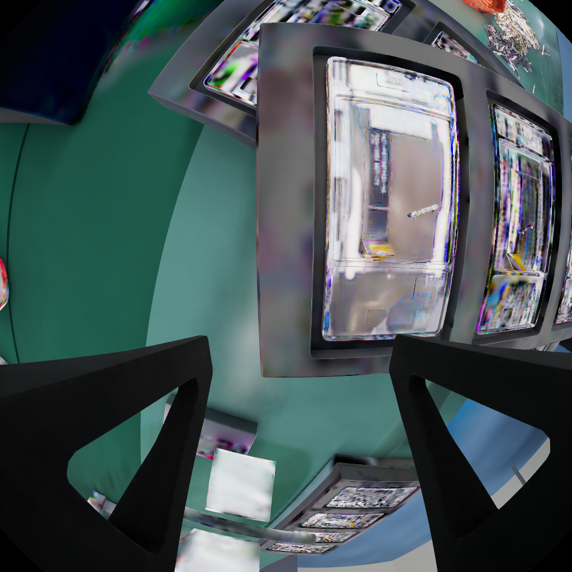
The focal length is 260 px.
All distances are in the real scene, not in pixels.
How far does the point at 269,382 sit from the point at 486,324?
0.821ft

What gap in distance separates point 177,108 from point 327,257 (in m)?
0.137

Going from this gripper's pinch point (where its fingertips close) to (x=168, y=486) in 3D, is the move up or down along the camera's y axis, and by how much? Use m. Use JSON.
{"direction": "down", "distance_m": 0.024}

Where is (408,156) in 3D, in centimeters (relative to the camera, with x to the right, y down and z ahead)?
(6.3, -6.6, 11.0)

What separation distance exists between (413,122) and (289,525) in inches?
23.77

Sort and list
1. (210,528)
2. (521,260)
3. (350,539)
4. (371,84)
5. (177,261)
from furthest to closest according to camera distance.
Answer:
(210,528), (350,539), (177,261), (521,260), (371,84)

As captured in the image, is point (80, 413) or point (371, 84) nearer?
point (80, 413)

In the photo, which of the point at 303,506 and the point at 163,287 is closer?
the point at 163,287

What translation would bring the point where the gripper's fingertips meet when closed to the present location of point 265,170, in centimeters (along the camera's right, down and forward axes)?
(-1.5, -7.4, 3.0)

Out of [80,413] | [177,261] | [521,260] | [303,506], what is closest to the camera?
[80,413]

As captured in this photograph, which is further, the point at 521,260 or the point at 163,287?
the point at 163,287

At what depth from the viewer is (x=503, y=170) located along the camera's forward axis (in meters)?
0.109

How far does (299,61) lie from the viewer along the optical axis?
0.301ft

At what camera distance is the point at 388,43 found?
0.086m

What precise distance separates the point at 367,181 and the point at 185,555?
318 mm

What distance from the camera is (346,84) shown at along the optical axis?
9.9 cm

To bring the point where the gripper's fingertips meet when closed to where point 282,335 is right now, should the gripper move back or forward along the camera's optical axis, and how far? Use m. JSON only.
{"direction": "forward", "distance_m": 0.053}

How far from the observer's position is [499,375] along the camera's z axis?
32mm

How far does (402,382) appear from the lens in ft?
0.224

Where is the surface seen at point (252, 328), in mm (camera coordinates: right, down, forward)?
(-38, 47, 286)

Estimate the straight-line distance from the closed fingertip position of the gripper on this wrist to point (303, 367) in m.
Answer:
0.062

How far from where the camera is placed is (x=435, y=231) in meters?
0.121

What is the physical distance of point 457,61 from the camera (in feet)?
0.280

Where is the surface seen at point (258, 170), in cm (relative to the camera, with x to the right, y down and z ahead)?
(-1.2, -5.2, 10.8)

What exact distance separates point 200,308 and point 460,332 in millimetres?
251

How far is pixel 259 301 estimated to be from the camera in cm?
12.6

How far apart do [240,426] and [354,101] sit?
360 mm
